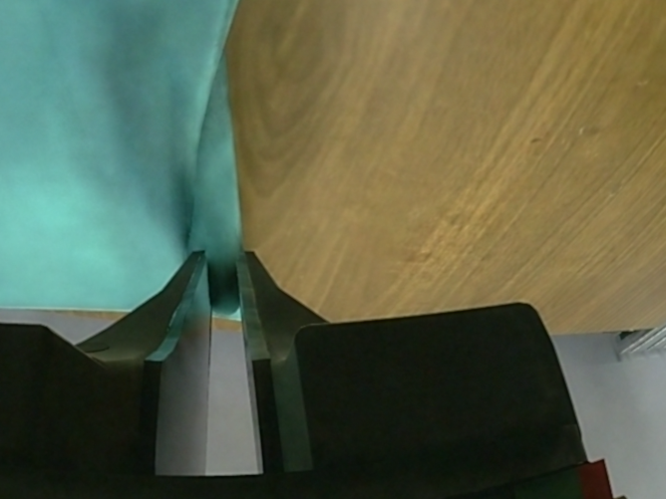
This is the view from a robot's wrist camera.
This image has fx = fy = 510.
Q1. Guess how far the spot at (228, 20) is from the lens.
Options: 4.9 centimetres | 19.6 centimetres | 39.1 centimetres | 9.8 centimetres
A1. 9.8 centimetres

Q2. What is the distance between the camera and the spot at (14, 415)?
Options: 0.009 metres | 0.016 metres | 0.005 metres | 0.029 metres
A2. 0.029 metres

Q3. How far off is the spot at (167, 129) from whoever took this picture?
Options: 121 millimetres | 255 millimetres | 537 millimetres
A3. 121 millimetres

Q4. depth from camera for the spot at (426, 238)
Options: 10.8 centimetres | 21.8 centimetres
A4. 21.8 centimetres

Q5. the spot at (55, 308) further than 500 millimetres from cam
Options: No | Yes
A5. No

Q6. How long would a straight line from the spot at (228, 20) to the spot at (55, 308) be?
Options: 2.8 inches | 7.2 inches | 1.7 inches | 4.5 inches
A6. 7.2 inches

